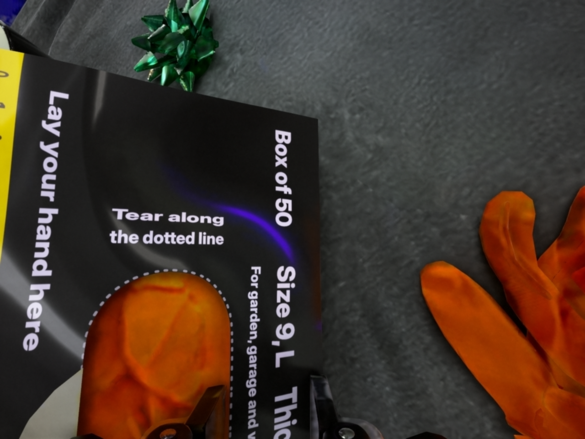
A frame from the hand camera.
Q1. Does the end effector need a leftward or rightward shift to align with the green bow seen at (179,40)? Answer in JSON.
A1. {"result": "left"}

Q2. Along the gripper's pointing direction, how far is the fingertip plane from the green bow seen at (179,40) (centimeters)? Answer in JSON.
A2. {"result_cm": 5.2}

